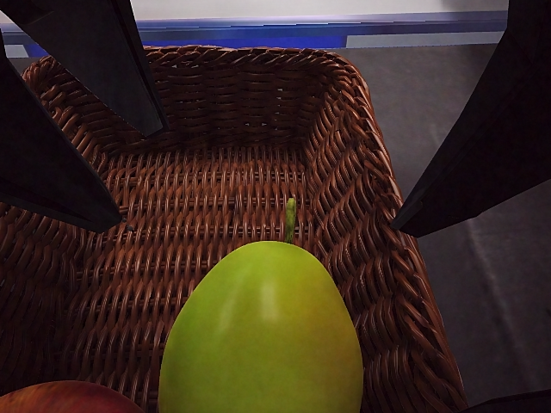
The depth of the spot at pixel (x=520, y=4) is 10.3 cm.
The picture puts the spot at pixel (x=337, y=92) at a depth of 26.7 cm.
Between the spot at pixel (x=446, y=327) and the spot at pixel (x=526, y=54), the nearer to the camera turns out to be the spot at pixel (x=526, y=54).
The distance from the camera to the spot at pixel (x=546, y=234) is 26.9 cm.
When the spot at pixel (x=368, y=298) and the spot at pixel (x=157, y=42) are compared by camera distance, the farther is the spot at pixel (x=157, y=42).
